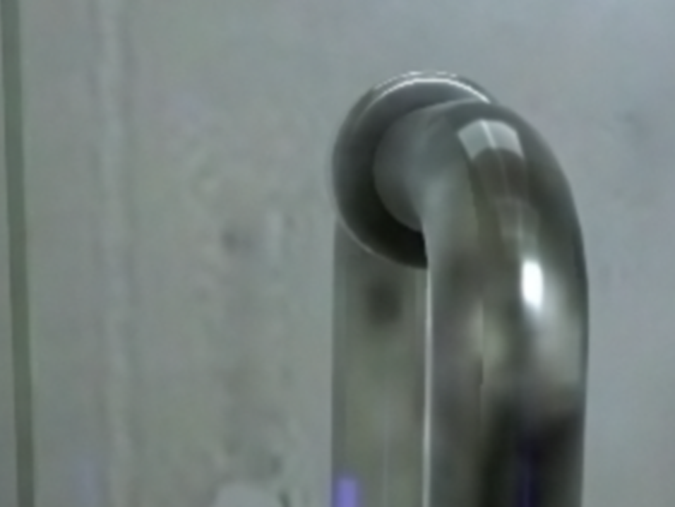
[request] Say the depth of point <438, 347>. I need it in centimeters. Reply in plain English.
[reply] I'd say 13.0 centimetres.
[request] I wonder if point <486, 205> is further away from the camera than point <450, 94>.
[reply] No
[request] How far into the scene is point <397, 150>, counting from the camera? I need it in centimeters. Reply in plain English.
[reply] Close to 15.5 centimetres.
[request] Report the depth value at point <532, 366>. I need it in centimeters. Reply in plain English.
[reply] I'd estimate 12.3 centimetres.
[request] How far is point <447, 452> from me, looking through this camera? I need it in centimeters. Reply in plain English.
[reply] Depth: 12.8 centimetres.
